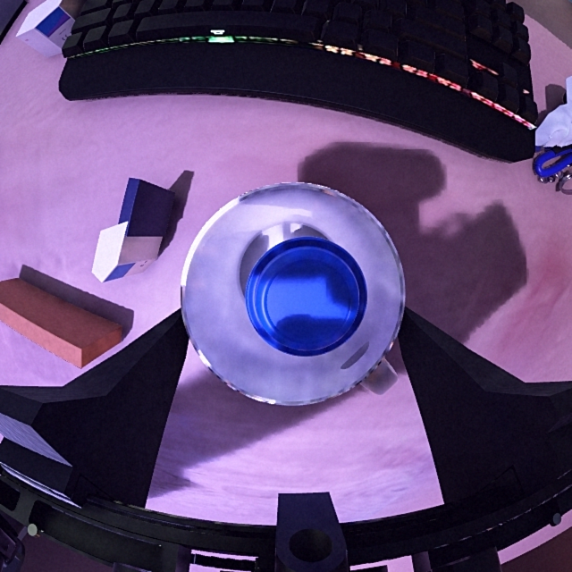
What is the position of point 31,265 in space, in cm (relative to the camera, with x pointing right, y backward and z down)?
(-20.7, -17.2, -1.6)

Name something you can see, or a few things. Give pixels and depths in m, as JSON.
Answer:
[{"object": "blue keychain", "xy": [552, 170], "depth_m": 0.146}]

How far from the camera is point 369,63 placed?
133 mm

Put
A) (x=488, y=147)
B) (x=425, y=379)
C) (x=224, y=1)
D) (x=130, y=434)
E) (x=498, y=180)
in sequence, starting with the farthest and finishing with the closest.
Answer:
(x=498, y=180), (x=488, y=147), (x=224, y=1), (x=425, y=379), (x=130, y=434)

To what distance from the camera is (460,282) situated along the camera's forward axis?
6.75 inches

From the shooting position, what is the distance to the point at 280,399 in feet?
0.33

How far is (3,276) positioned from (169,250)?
0.18 metres

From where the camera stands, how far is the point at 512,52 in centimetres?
11.4

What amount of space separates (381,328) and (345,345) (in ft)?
0.08

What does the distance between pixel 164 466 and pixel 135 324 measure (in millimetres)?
127

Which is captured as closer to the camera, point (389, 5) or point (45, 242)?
point (389, 5)

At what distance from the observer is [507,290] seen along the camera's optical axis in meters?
0.17

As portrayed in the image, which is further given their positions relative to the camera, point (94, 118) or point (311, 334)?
point (94, 118)

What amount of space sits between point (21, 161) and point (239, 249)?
0.22 metres

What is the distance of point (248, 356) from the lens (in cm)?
12.4

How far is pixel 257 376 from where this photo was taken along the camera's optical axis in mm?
113

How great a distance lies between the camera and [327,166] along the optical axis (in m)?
0.16

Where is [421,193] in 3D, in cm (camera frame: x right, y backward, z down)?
(8.5, -16.3, -5.8)
